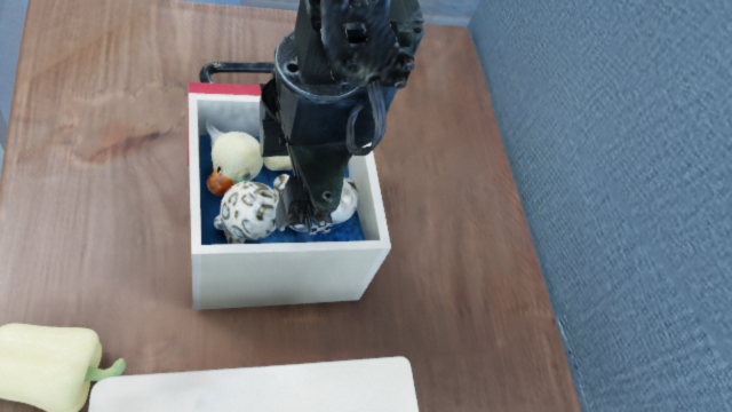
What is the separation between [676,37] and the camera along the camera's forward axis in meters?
0.347

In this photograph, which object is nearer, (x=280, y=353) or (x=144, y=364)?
(x=144, y=364)

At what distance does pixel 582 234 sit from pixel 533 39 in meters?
0.170

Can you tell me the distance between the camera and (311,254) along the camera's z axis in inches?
13.61

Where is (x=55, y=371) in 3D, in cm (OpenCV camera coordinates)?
(-16.5, 8.8, 31.7)

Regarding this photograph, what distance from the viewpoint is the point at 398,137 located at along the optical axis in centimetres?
50.9

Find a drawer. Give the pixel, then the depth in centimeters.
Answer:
(334, 262), 36.1 centimeters

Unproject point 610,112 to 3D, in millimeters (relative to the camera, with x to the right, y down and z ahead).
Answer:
(165, -63, 402)

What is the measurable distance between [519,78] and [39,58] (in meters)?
0.389

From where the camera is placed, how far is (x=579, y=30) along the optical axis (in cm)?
43.4

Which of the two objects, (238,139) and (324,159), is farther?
(238,139)

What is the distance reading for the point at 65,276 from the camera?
38.6cm

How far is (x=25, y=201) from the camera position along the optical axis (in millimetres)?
404

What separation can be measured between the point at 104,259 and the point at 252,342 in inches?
4.46

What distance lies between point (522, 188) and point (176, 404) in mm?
343

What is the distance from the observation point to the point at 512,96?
525 mm

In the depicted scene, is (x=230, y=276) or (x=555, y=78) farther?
(x=555, y=78)

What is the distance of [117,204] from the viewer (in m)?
0.419
